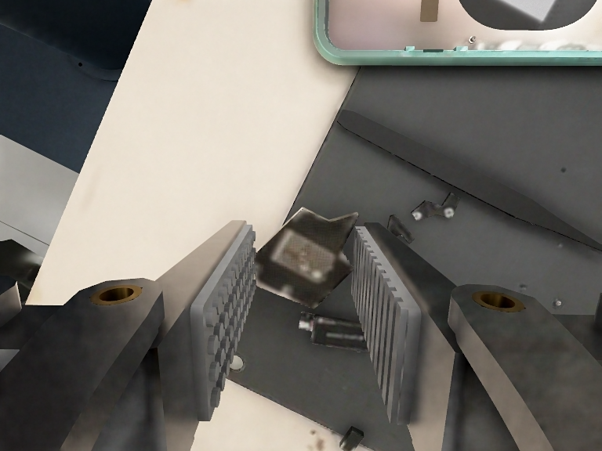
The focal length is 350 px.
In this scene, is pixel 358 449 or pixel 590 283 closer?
pixel 590 283

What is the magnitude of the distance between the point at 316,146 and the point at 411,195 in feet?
0.14

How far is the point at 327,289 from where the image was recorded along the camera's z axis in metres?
0.11

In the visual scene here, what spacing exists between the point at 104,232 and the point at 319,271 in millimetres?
105

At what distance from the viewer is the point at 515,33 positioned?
128mm

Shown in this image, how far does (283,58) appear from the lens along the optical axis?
138mm

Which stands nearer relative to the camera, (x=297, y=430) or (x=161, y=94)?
(x=161, y=94)

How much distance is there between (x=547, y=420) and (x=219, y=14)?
0.16 m

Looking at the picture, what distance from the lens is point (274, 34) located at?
0.14m

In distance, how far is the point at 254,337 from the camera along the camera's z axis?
0.512 ft

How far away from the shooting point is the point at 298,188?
0.15 m

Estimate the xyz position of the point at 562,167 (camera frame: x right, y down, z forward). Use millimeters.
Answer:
(102, -23, 137)

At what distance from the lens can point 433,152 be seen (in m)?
0.14

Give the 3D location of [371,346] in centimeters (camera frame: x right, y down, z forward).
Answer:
(1.6, 2.7, 7.8)

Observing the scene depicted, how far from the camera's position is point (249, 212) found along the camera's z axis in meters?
0.15

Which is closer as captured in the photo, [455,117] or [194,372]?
[194,372]

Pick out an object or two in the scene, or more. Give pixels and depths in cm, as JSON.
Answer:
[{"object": "dark angular block", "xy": [296, 267], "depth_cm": 10.6}, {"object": "small dark phone component", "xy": [393, 225], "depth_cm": 14.3}, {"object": "black tweezers", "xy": [492, 197], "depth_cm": 13.5}, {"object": "small zigzag phone component", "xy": [422, 213], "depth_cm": 14.1}]

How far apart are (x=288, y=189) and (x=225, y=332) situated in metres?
0.09
